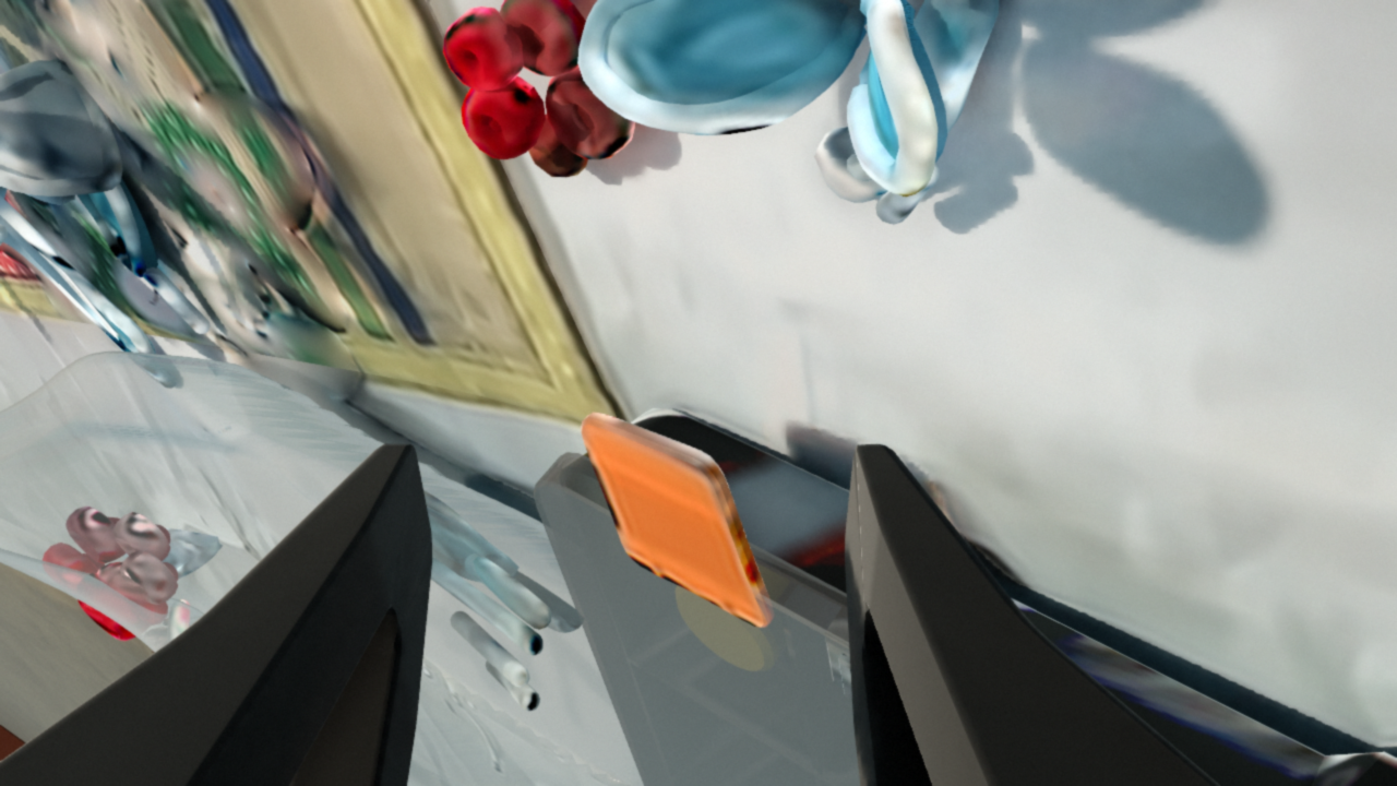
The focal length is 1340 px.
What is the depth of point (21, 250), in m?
0.51
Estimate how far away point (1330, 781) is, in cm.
26.5
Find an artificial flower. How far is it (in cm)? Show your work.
Pixel: (42, 156)
Opposite edges: (61, 62), (61, 196)
Span in the image = 196 - 62 = 134 px
True span ≈ 4.1 cm
Distance = focal length * true span / span in the image = 1340 * 4.1 / 134 = 41.0 cm
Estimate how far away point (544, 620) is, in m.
0.40
